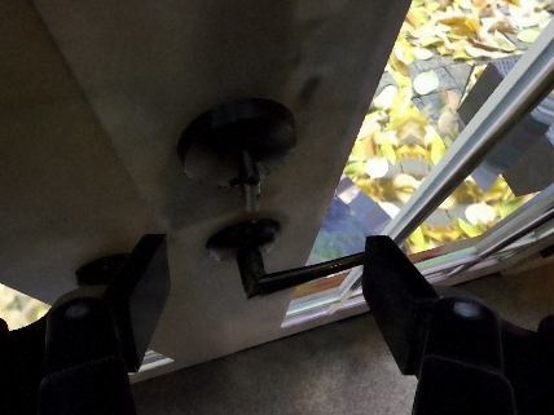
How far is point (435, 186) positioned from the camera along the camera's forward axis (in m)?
0.404

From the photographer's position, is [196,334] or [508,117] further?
[196,334]

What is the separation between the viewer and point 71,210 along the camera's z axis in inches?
8.48

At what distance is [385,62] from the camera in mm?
187

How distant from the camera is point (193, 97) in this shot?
167 millimetres

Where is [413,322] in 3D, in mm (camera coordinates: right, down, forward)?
(31, 26, 88)

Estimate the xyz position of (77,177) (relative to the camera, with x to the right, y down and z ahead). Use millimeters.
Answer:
(-104, -15, 191)

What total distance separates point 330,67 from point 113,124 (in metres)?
0.103

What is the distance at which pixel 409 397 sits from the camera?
110.7cm

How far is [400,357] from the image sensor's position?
0.094 m

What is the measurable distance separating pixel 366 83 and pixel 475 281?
127.3 centimetres

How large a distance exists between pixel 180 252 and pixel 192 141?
0.160m

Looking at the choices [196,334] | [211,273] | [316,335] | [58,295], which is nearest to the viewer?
[58,295]

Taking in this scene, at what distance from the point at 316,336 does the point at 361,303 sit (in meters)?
0.240

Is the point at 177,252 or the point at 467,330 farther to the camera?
the point at 177,252

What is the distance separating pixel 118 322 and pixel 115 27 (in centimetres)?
9.9

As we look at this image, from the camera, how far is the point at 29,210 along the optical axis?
0.203 m

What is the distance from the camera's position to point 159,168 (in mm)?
205

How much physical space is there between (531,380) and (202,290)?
0.394m

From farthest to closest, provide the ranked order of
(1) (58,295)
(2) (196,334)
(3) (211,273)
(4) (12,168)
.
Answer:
(2) (196,334)
(3) (211,273)
(1) (58,295)
(4) (12,168)

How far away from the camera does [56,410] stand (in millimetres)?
48

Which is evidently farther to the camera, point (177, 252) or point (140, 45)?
point (177, 252)

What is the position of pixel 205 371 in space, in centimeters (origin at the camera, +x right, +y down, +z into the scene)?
(-21.2, 48.2, 110.1)
